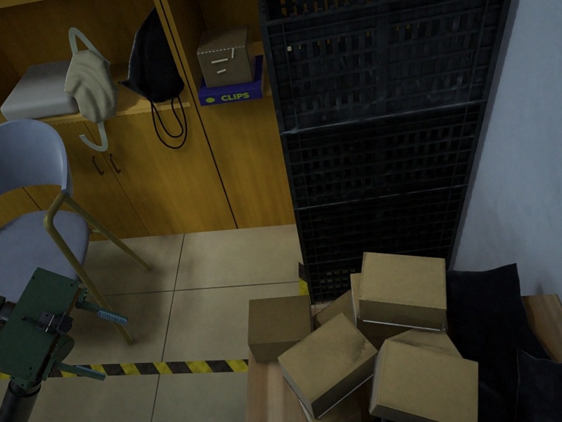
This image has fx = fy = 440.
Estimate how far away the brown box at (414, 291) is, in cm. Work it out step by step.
True span ≈ 12.5 cm
Edges: (359, 287), (446, 294)
Apparent span = √((446 − 359)² + (294 − 287)²) = 87 px
Depth = focal length × true span / apparent span = 440 × 12.5 / 87 = 63.2 cm
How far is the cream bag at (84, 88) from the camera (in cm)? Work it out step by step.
True span ≈ 19.0 cm
Edges: (65, 87), (118, 91)
Apparent span = √((118 − 65)² + (91 − 87)²) = 53 px
Depth = focal length × true span / apparent span = 440 × 19.0 / 53 = 157.7 cm
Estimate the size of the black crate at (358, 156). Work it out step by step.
True span ≈ 50.7 cm
Edges: (286, 174), (477, 143)
Apparent span = √((477 − 286)² + (174 − 143)²) = 193 px
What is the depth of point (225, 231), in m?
2.048
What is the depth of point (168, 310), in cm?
182.1
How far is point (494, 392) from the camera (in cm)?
71.1
